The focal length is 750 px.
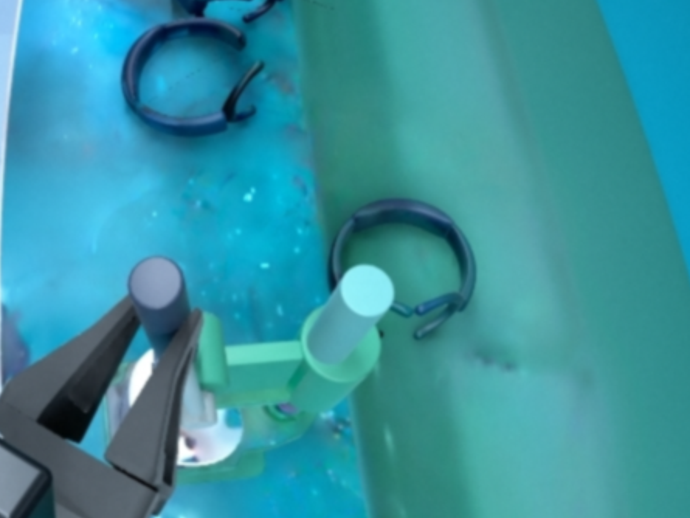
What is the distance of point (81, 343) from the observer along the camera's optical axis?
279mm

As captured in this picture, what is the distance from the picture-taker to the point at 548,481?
2.543 ft

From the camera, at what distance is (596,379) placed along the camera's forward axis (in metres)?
0.841

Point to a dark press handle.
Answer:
(163, 279)

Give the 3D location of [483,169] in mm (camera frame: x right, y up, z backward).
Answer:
(170, 113, -920)

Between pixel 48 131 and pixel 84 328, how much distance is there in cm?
23.6

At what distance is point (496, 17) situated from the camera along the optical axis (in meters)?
1.039

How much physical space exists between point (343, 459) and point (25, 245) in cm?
39.7

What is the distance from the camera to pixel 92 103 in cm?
82.2

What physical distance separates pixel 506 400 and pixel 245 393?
1.099ft

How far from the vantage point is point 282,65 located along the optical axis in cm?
90.5

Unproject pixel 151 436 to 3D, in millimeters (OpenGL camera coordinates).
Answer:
(-72, -63, -263)

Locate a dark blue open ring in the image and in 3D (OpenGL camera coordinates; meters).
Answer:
(217,126), at (-0.140, 0.145, -0.806)

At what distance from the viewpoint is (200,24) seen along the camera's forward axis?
0.853m

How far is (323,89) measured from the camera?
90.9 cm
